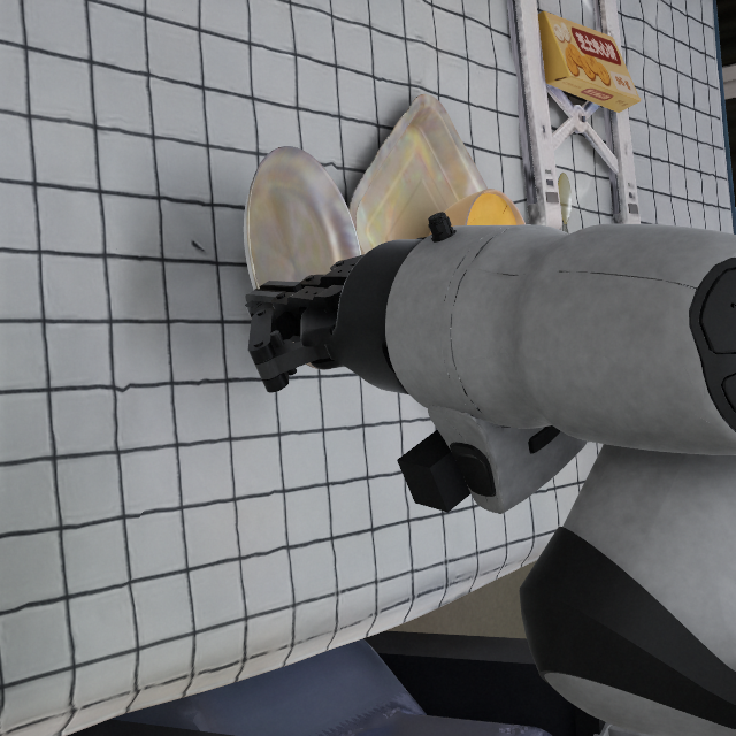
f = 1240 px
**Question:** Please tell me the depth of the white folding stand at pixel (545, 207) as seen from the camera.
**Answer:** 1125 mm

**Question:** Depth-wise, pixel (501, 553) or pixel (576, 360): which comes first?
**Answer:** pixel (576, 360)

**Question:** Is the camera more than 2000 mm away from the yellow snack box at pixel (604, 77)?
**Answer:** no

